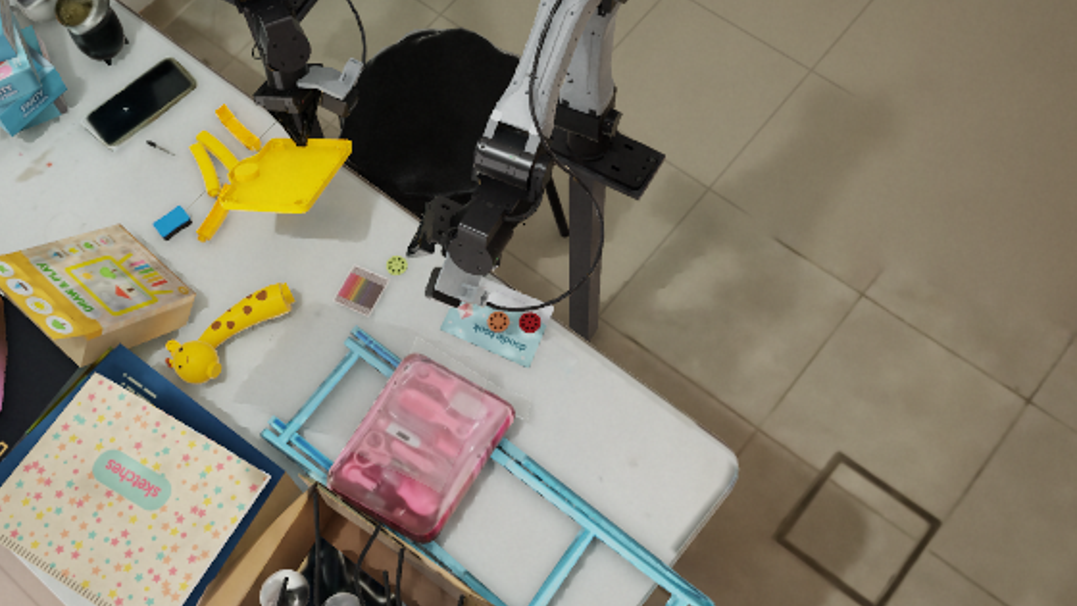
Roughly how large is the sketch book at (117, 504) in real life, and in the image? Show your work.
Real size ≈ 23.7 cm
Opposite edges: (65, 586), (174, 417)
Size in pixels = √((174 - 65)² + (586 - 417)²) = 201 px
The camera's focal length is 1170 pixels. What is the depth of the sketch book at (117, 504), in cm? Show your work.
Distance from the camera = focal length · real size / size in pixels = 1170 · 23.7 / 201 = 138.0 cm
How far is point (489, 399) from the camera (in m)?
1.521
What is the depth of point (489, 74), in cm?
201.6
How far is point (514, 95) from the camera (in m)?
1.307
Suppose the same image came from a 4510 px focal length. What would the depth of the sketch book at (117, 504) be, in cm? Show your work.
Distance from the camera = focal length · real size / size in pixels = 4510 · 23.7 / 201 = 531.8 cm
